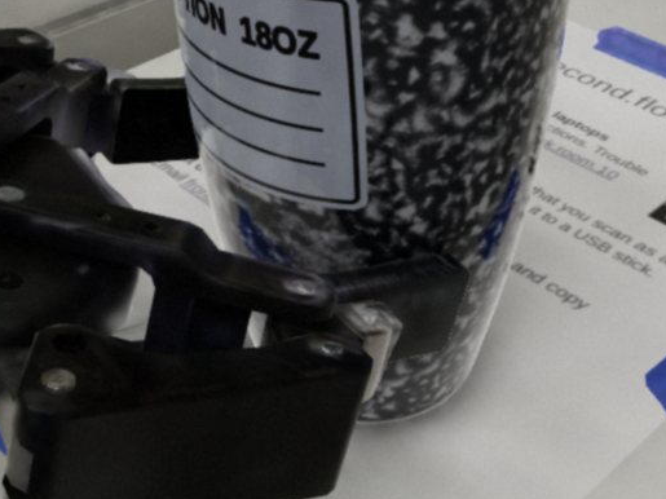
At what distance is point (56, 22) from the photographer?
42.6cm

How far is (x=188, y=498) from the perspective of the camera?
0.596ft

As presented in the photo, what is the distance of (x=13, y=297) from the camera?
0.187 m

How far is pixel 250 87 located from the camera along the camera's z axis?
217 millimetres

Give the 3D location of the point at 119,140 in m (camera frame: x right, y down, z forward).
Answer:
(-0.054, -0.028, 0.280)

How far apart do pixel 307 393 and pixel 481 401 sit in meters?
0.120

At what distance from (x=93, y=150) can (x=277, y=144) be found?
0.075 m

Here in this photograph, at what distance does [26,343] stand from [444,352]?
11.4cm

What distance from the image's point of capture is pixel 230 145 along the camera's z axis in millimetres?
232

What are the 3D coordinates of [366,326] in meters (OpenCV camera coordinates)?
(0.006, 0.014, 0.210)

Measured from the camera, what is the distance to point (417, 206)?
0.228 m

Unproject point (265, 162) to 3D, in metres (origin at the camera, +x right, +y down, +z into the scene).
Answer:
(-0.014, -0.018, 0.227)

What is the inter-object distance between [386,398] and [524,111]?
0.086 metres

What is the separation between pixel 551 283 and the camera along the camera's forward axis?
329mm

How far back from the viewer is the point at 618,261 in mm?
337

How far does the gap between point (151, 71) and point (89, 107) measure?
0.540ft

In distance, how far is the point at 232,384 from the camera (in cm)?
17.5

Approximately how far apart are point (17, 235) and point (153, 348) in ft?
0.106
